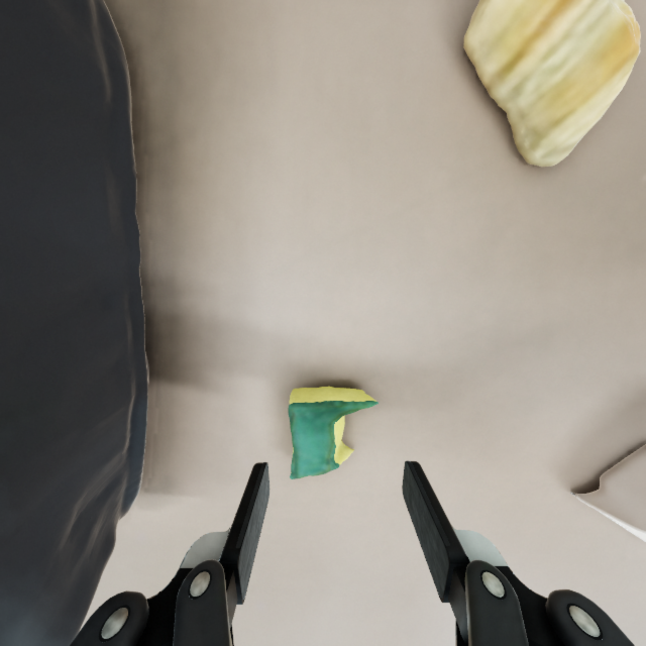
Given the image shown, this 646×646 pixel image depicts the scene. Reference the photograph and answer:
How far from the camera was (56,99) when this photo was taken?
8.1 cm

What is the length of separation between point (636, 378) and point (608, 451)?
69mm

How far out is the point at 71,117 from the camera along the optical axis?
0.285 ft

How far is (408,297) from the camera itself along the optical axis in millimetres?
145

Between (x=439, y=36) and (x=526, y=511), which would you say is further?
(x=526, y=511)

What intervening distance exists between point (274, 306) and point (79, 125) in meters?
0.116

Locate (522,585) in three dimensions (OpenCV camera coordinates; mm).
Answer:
(60, 79, 62)

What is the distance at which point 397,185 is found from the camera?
129 mm

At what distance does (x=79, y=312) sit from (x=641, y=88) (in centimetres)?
32.8

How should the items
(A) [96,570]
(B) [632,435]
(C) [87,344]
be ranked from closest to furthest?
(C) [87,344]
(A) [96,570]
(B) [632,435]

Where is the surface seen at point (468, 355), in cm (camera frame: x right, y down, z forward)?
(10.9, 2.4, 15.6)

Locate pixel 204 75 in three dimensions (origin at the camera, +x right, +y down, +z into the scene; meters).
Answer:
(-0.066, -0.137, 0.115)

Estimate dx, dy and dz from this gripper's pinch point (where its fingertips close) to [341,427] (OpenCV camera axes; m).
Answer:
(0.008, 0.004, 0.046)

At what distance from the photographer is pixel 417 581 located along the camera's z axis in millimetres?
210

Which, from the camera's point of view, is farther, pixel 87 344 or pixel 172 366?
pixel 172 366

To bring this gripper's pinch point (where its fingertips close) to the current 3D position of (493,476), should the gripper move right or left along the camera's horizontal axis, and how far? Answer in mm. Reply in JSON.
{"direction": "right", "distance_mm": 142}

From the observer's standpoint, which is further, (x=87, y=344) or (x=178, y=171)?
(x=178, y=171)

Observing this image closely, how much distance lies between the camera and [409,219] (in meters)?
0.134

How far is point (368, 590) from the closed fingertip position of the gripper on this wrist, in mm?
225

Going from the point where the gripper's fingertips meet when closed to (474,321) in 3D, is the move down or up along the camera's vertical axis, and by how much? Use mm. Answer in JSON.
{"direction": "up", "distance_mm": 76}

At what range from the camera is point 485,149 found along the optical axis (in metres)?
0.126

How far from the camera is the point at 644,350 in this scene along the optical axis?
15.7 cm

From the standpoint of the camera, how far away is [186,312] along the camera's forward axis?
0.145 m

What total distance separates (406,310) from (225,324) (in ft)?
0.419

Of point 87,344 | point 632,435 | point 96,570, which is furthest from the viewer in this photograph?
point 632,435

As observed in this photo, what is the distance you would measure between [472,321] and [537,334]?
51mm

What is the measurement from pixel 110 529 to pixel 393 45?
0.338m
